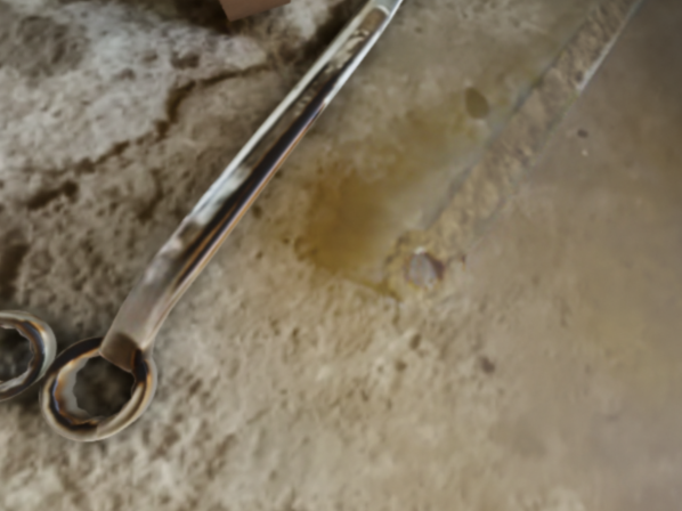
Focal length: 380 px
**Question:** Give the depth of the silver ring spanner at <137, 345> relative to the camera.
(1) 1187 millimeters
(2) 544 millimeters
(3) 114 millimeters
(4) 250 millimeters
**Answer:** 3

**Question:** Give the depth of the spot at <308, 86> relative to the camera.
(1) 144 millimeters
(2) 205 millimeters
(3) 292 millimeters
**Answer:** 1

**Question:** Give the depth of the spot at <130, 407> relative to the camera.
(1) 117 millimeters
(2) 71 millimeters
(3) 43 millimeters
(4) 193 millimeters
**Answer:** 1

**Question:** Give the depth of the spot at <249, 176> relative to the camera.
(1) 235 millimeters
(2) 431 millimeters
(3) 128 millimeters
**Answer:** 3

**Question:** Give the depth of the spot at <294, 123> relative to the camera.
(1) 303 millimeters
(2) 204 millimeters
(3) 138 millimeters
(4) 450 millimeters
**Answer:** 3

